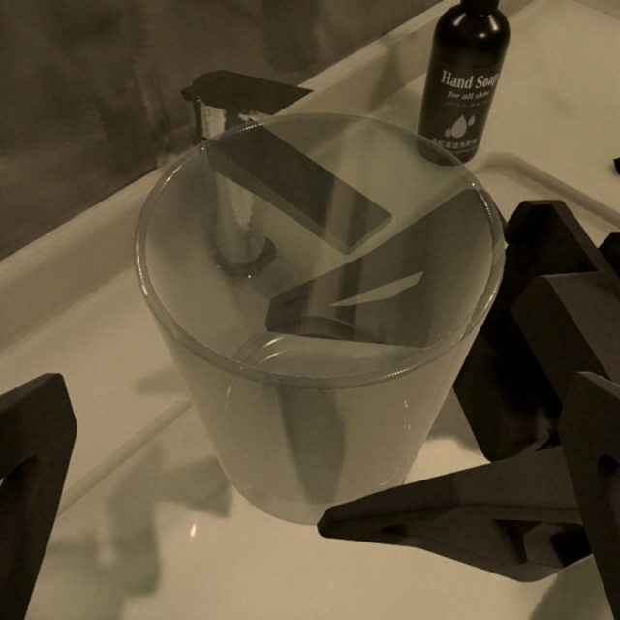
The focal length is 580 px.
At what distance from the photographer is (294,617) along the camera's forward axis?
0.456 m

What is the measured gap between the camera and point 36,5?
0.314 m

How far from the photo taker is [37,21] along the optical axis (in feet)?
1.047

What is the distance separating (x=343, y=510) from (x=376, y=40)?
515mm

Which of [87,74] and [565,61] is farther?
[565,61]

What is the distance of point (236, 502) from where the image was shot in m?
0.508

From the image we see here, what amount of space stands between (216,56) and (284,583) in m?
0.414

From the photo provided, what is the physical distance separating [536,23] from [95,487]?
0.680 meters

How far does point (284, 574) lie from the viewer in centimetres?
47.5

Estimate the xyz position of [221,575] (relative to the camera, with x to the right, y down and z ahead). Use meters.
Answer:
(-0.072, 0.215, 0.468)

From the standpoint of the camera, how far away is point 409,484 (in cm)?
14.1

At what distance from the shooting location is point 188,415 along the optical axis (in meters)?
0.459

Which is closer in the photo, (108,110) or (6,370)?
(108,110)

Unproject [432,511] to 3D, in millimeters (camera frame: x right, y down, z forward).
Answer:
(29, 48, 139)

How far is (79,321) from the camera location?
1.433 feet

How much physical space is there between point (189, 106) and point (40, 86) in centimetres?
11.6

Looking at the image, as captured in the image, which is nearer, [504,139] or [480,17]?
[480,17]
